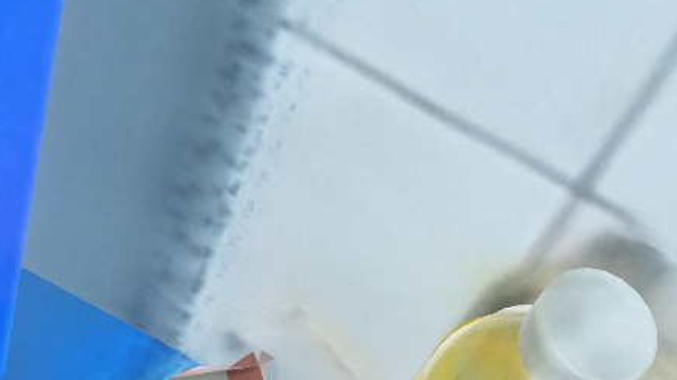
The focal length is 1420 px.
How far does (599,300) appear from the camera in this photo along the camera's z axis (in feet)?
1.088

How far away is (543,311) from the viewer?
0.326m

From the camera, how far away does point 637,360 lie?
1.067 feet

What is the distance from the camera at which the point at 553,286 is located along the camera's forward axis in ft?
1.085

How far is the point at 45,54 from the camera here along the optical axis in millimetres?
323

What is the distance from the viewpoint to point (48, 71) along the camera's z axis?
0.335 m

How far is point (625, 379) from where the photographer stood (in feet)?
1.057

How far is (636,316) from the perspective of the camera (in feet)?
1.089

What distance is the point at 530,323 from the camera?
332mm
